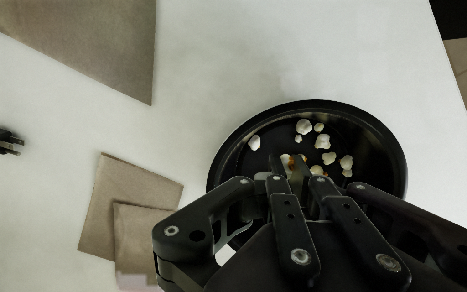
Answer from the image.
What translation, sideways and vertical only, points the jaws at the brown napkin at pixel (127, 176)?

16.8cm left and 5.3cm down.

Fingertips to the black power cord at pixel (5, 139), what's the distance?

30.3cm.

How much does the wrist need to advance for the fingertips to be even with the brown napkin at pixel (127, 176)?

7.5cm.

